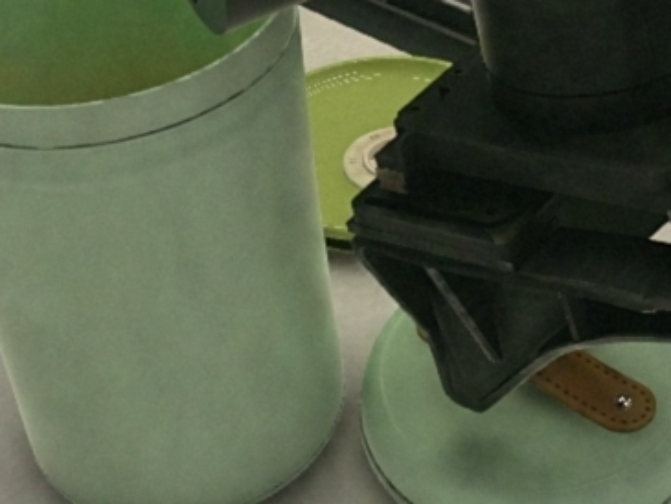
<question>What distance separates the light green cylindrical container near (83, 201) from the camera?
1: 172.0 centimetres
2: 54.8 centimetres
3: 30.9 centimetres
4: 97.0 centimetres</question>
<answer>3: 30.9 centimetres</answer>
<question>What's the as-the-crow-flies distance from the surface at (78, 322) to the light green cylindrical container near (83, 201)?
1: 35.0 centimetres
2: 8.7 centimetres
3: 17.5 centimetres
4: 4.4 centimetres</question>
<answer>4: 4.4 centimetres</answer>
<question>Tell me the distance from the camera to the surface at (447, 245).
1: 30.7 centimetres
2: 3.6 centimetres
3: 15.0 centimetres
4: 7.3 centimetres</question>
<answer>1: 30.7 centimetres</answer>
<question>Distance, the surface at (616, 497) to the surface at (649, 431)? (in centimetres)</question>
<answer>2.4 centimetres</answer>
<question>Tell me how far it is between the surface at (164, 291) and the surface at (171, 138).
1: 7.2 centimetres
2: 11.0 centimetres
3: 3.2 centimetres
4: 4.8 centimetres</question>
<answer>4: 4.8 centimetres</answer>
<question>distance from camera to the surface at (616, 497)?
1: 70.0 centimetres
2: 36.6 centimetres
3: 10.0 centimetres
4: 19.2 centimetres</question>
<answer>2: 36.6 centimetres</answer>
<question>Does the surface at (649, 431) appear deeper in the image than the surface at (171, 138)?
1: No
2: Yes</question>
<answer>2: Yes</answer>
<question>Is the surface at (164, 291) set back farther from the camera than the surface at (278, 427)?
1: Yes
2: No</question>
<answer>2: No</answer>
